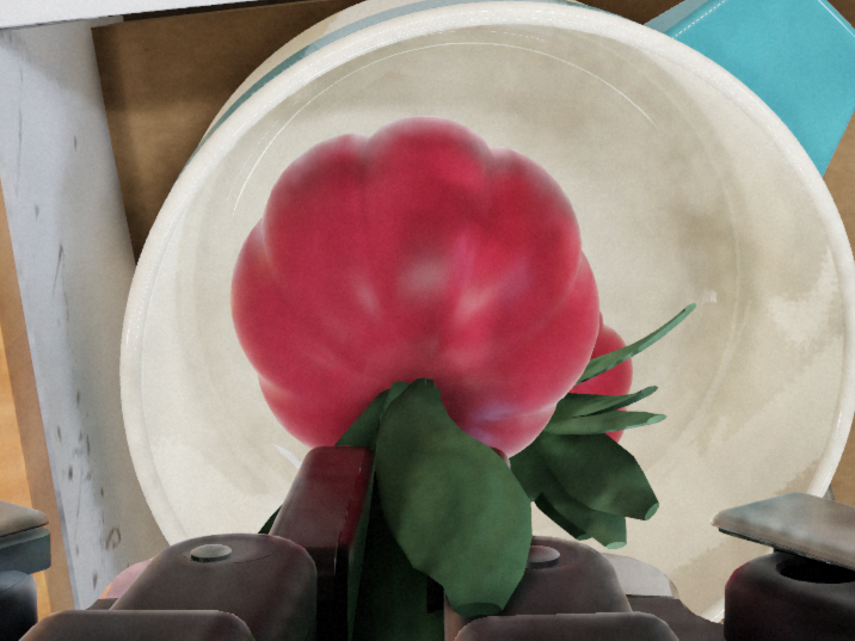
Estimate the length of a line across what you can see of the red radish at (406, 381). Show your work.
Real size ~ 3.7 cm
Edge pixels: (283, 428), (599, 308)
Apparent size = sqrt((599 - 283)**2 + (428 - 308)**2) = 338 px
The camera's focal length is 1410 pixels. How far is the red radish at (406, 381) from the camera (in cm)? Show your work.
Distance = focal length * real size / apparent size = 1410 * 3.7 / 338 = 15.4 cm
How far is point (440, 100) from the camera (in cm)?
27.5
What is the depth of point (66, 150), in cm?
24.4
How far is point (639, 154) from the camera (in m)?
0.283
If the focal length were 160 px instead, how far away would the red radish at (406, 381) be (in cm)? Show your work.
Distance = focal length * real size / apparent size = 160 * 3.7 / 338 = 1.8 cm
